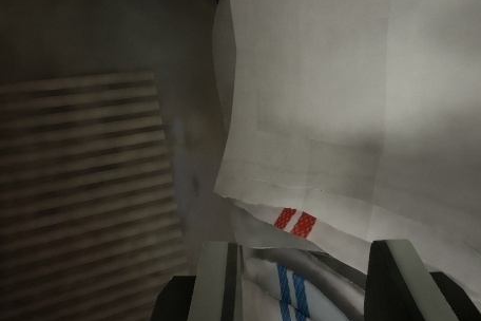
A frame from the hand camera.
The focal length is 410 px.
the surface at (445, 72) depth from viewpoint	108mm
the surface at (85, 176) L-R distance from jaws	left 138mm
side offset from the gripper to the surface at (381, 185)	right 26mm
the surface at (445, 72) side-to-side offset from the jaws	right 39mm
the surface at (381, 185) depth estimate	124mm
